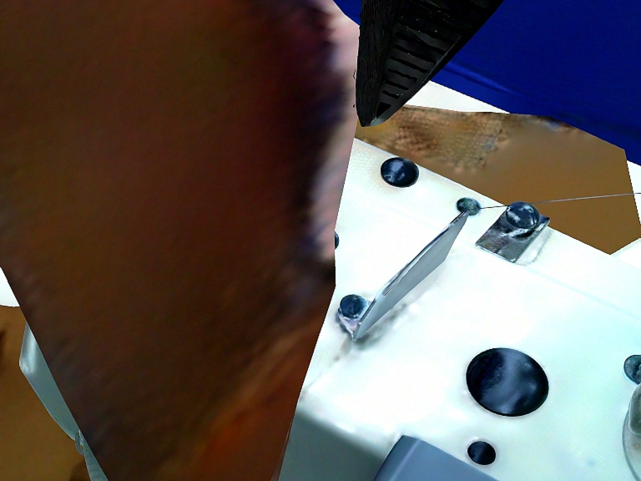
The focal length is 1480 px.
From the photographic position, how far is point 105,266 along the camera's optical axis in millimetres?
341

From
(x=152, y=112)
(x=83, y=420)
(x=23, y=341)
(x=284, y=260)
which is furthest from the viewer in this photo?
(x=23, y=341)

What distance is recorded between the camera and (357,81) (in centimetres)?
34.0

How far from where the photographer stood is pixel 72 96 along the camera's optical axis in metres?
0.37

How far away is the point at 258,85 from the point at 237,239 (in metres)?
0.04

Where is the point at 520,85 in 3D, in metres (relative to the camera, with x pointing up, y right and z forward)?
(0.100, 0.129, 0.950)

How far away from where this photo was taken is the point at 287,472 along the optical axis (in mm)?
429

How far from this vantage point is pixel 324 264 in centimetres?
34.1

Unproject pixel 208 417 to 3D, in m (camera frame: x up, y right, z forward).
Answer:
(-0.038, -0.024, 0.319)

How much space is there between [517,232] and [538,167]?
0.31m

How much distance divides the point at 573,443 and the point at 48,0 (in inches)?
7.19

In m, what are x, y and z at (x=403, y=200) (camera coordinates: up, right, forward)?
(0.012, 0.026, 0.462)

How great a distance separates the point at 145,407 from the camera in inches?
12.59

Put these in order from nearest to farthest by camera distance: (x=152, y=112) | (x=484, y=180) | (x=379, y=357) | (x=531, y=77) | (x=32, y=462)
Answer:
(x=152, y=112) → (x=379, y=357) → (x=32, y=462) → (x=484, y=180) → (x=531, y=77)

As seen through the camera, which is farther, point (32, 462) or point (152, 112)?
point (32, 462)

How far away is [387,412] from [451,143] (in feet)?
1.22

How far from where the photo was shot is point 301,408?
40.6cm

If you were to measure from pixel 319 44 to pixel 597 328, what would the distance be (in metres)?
0.12

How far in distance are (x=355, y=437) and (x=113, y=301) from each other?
0.314ft

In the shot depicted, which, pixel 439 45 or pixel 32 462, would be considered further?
pixel 32 462

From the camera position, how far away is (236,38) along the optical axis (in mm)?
373

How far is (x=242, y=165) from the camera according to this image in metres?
0.35
